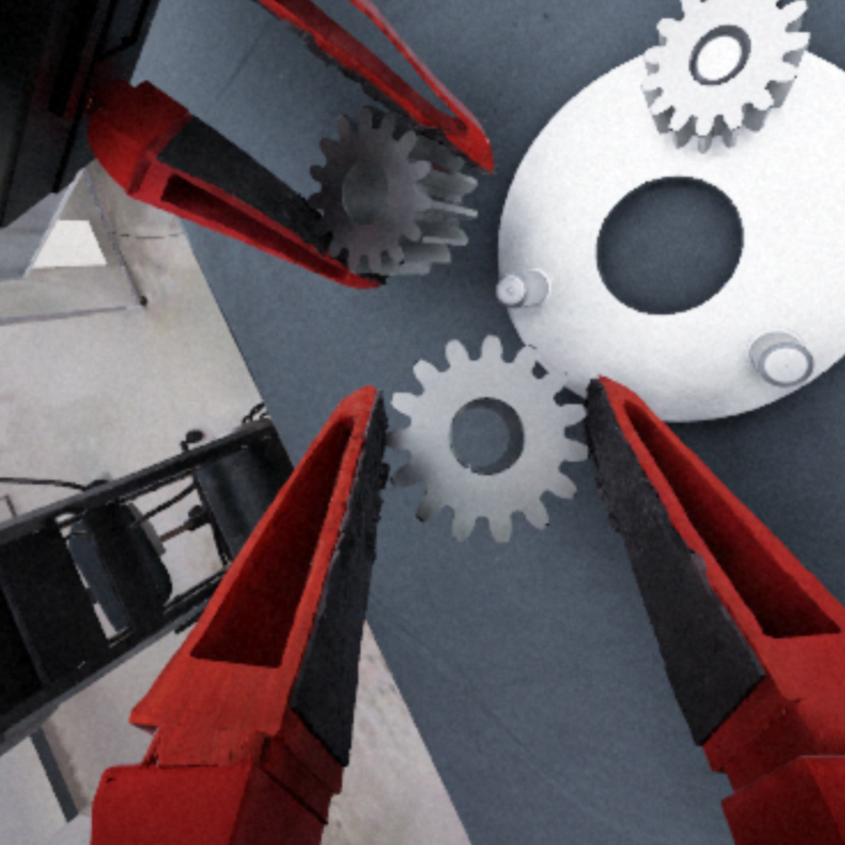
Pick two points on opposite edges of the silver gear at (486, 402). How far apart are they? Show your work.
Actual size ~ 3.8 cm
Endpoints: (486, 335), (486, 523)
Apparent size = 523 - 335 = 188 px
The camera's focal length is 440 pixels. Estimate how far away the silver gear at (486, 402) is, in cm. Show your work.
Distance = focal length * actual size / apparent size = 440 * 3.8 / 188 = 8.9 cm
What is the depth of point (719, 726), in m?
0.053
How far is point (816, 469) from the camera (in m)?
0.166
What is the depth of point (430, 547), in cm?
26.6
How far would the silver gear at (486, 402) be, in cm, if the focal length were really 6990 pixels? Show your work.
Distance = focal length * actual size / apparent size = 6990 * 3.8 / 188 = 141.3 cm
